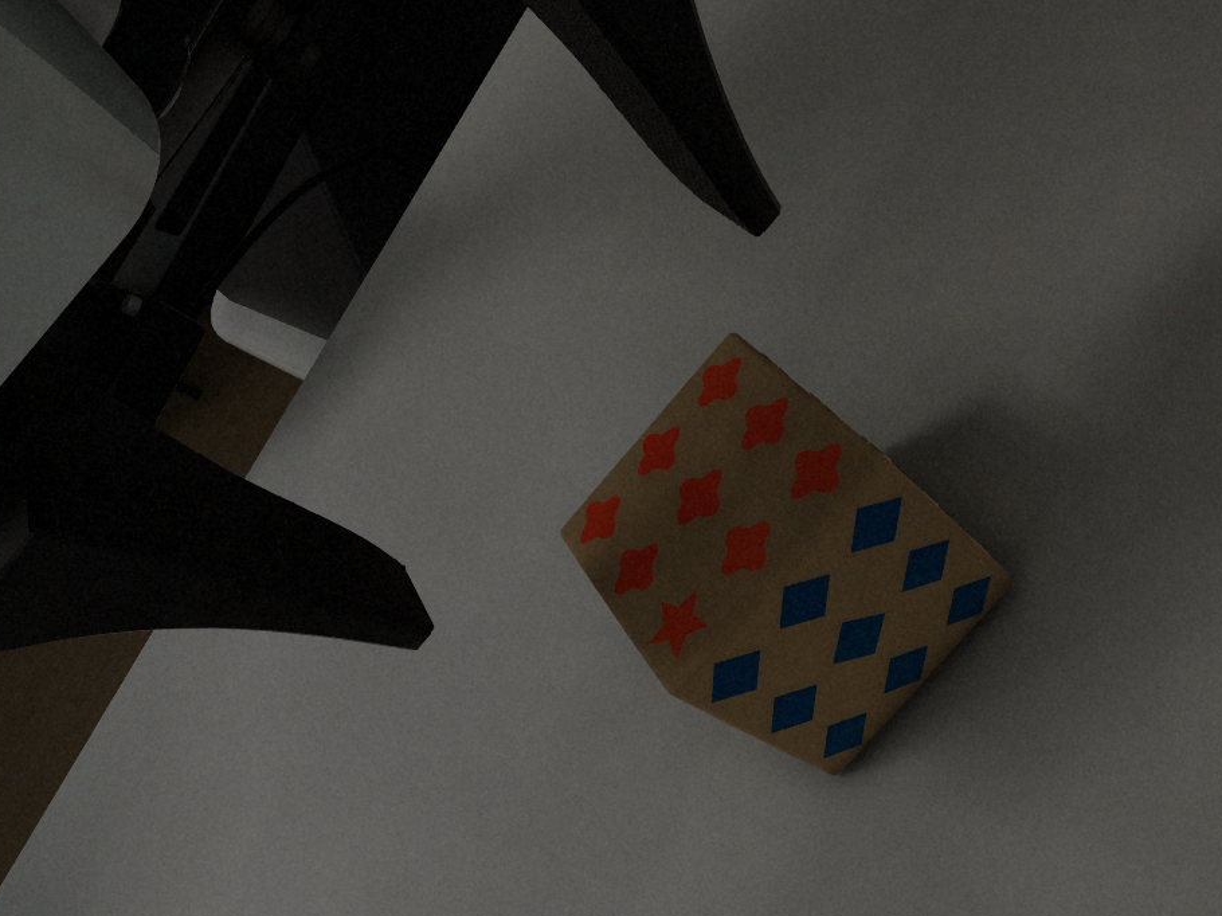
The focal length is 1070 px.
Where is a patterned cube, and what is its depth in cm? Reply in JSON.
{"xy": [751, 496], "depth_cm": 19.4}
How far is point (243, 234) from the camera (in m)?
0.54
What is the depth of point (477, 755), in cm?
30.4
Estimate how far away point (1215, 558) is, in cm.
19.6
